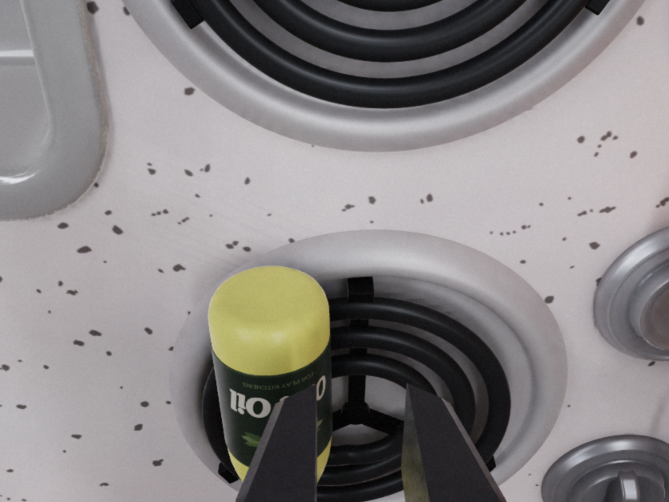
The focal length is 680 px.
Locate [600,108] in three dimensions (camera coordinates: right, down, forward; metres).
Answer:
(0.072, -0.038, 0.186)

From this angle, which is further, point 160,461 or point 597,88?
point 160,461

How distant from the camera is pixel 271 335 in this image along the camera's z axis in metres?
0.169

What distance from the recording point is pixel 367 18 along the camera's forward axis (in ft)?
0.551

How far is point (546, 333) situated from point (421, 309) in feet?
0.143

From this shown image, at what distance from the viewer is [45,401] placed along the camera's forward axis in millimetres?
246

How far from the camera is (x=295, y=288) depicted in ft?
0.597

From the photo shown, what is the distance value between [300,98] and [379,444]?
0.424 feet

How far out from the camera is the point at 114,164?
0.633 ft

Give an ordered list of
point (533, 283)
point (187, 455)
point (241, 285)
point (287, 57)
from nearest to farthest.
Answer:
point (287, 57)
point (241, 285)
point (533, 283)
point (187, 455)

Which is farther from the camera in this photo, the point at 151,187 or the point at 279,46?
the point at 151,187

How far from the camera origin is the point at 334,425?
24.1 centimetres

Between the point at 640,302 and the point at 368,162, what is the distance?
96mm

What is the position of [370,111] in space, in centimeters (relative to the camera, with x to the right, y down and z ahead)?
(0.9, -3.6, 18.0)

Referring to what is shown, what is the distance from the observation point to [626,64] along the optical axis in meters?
0.179

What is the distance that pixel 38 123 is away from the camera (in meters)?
0.211

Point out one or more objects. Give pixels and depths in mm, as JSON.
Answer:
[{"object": "silver round disc", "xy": [649, 294], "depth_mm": 210}]

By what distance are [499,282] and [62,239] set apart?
5.27 inches
